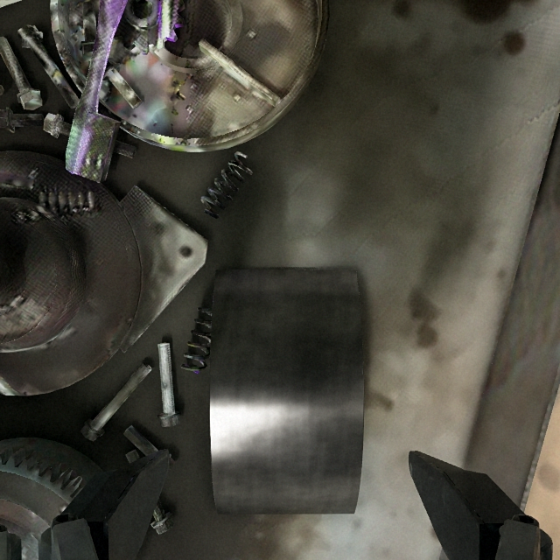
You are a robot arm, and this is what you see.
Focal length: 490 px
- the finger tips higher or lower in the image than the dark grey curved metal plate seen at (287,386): Lower.
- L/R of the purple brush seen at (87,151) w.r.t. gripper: Left.
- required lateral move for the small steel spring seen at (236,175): Left.
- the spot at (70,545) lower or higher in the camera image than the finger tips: Lower.
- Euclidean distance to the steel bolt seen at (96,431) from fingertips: 9.5 cm.
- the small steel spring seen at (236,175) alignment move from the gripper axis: 2.2 cm left, then 10.5 cm up.
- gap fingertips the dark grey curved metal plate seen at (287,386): 3.1 cm.
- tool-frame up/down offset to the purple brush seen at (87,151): 11.4 cm up.
